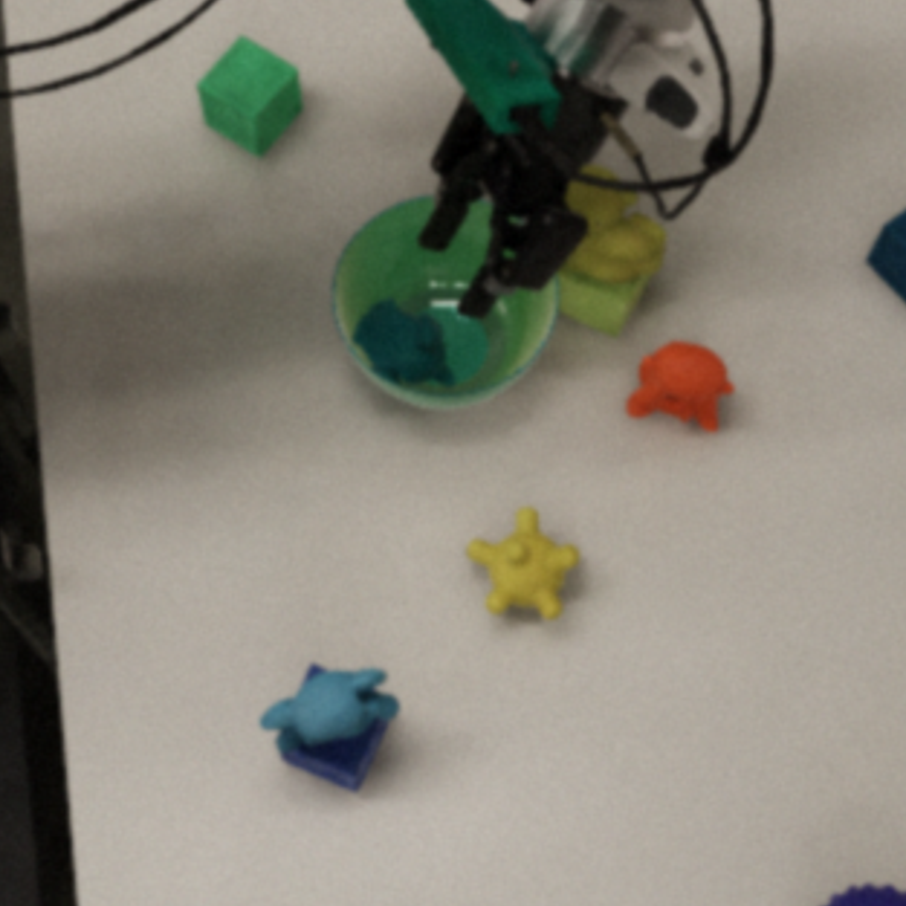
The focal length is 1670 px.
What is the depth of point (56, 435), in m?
1.164
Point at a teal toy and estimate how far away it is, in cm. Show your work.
Pixel: (383, 325)
Endpoints: (356, 325), (445, 362)
Size in the image = √((445 - 356)² + (362 - 325)²) = 96 px
True size ≈ 6.6 cm
Depth = focal length × true size / size in the image = 1670 × 6.6 / 96 = 114.8 cm
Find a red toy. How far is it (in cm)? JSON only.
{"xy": [684, 377], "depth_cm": 108.4}
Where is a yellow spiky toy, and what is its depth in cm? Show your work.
Pixel: (510, 562)
Endpoints: (486, 598), (567, 544)
Size in the image = √((567 - 486)² + (598 - 544)²) = 97 px
True size ≈ 6.2 cm
Depth = focal length × true size / size in the image = 1670 × 6.2 / 97 = 106.7 cm
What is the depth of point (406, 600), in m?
1.106
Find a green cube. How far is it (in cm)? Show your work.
Pixel: (238, 85)
Endpoints: (214, 66), (289, 125)
Size in the image = √((289 - 214)² + (125 - 66)²) = 95 px
True size ≈ 7.4 cm
Depth = focal length × true size / size in the image = 1670 × 7.4 / 95 = 130.1 cm
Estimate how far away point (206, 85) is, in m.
1.213
